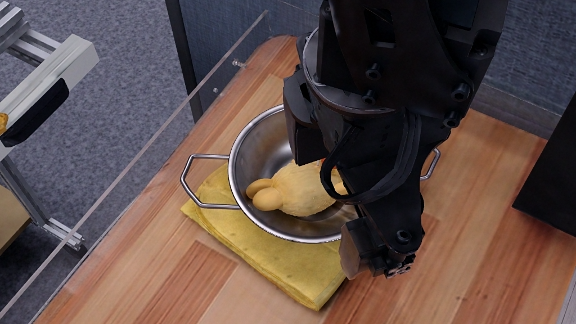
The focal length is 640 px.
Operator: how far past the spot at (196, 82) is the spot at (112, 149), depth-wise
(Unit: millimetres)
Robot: Roughly 471 mm.
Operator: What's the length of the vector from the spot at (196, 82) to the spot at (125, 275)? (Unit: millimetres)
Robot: Best guess: 346 mm.
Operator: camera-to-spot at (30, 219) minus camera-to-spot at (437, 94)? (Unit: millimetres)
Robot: About 811 mm further away.
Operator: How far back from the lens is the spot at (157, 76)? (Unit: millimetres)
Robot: Close to 1248 mm.
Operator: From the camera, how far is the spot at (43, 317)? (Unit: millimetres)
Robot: Estimated at 357 mm.
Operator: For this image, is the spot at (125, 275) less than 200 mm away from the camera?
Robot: Nope
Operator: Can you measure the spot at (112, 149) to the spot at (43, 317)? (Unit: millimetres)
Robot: They're about 823 mm apart.
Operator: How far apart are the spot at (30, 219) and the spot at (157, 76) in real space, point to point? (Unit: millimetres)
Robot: Somewhere around 395 mm.
